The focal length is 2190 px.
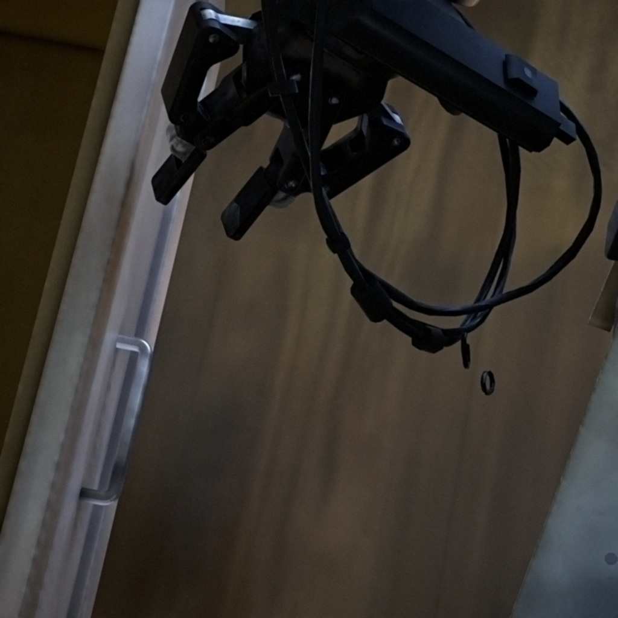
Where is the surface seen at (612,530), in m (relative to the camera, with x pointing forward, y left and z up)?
(0.894, -0.124, -0.090)

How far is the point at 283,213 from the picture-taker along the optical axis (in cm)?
192.2

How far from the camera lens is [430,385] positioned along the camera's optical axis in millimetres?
1860

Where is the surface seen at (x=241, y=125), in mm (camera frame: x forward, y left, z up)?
(1111, 34, 93)

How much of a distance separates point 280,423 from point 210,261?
0.162 meters

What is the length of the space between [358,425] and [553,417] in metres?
0.166

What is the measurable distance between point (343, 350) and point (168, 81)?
781 millimetres

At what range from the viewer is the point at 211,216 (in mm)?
1917

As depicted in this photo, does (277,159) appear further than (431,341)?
Yes

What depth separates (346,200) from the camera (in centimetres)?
193.1

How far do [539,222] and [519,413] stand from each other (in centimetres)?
18.3

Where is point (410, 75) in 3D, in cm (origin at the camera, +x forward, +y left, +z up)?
(101.2, -4.7, 10.8)

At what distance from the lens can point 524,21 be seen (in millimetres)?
2019

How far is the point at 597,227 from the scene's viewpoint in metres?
1.932

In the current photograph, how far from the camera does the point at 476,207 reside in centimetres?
193.4

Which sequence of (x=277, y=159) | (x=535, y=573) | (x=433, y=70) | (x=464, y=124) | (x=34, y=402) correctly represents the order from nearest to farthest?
(x=535, y=573), (x=433, y=70), (x=34, y=402), (x=277, y=159), (x=464, y=124)

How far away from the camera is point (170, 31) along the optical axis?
3.829 feet

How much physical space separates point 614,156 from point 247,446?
43.2 cm

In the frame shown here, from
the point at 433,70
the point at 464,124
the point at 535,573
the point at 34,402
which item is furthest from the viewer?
the point at 464,124

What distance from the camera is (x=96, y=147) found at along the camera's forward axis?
1.139 meters

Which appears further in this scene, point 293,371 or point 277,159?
point 293,371

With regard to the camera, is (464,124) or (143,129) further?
(464,124)

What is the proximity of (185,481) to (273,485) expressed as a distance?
0.073 metres
